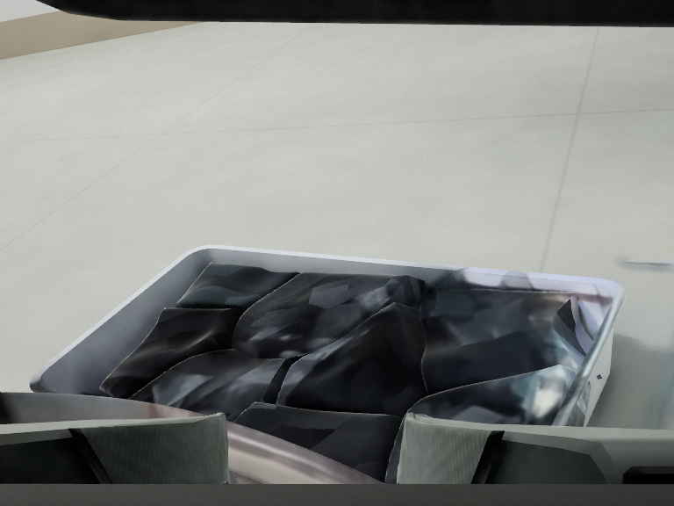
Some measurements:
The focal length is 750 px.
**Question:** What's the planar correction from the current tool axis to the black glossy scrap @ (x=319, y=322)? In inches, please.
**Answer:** The sideways and vertical offset from the gripper's axis to the black glossy scrap @ (x=319, y=322) is 0.3 inches to the left and 3.5 inches down.

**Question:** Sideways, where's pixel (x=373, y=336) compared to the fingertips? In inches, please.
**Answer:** 1.1 inches to the right to line up with pixel (x=373, y=336).

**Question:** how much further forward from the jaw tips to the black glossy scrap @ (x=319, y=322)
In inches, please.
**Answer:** About 15.6 inches, forward only.

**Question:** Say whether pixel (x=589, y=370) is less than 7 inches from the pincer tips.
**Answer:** No

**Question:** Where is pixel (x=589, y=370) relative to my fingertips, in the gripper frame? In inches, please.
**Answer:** The hand-frame displacement from the fingertips to pixel (x=589, y=370) is 5.6 inches to the right, 3.4 inches down and 11.4 inches forward.

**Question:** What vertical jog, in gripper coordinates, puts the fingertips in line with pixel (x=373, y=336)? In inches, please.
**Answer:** The up/down offset of pixel (x=373, y=336) from the tool axis, in the gripper's own frame, is 3.4 inches down.

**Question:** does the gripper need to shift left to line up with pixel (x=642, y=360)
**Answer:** No

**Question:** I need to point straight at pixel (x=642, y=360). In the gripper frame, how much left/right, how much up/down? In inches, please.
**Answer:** Aligning the claw with pixel (x=642, y=360) in the tool frame takes 8.1 inches to the right and 4.3 inches down.

